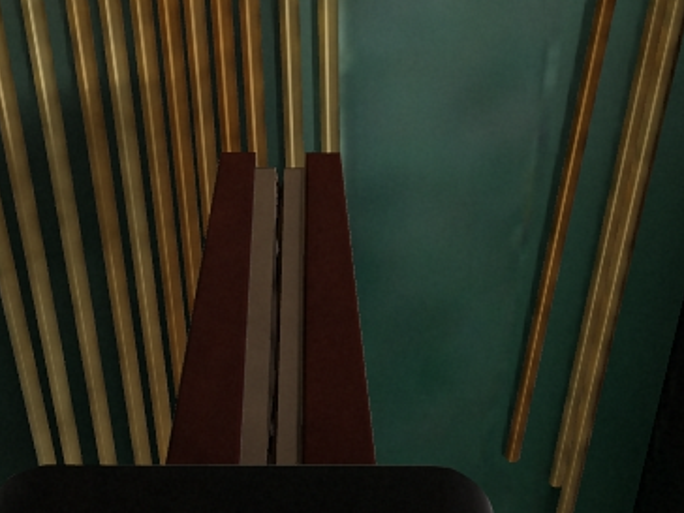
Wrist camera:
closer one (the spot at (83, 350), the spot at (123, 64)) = The spot at (123, 64)
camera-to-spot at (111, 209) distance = 174 millimetres
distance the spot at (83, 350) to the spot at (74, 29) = 51 millimetres
